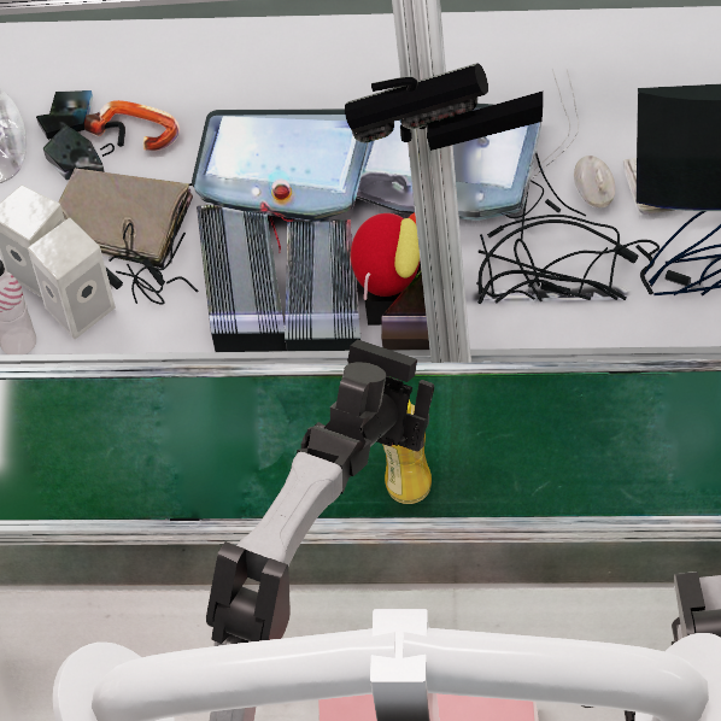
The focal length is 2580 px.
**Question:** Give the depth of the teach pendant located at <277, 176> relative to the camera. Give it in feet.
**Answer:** 14ft

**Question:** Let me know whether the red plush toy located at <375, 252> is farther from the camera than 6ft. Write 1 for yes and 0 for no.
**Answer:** 1

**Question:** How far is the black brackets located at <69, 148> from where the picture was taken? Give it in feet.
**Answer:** 15ft

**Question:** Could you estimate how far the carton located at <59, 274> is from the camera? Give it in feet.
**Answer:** 14ft

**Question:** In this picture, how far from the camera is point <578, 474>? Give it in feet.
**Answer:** 12ft

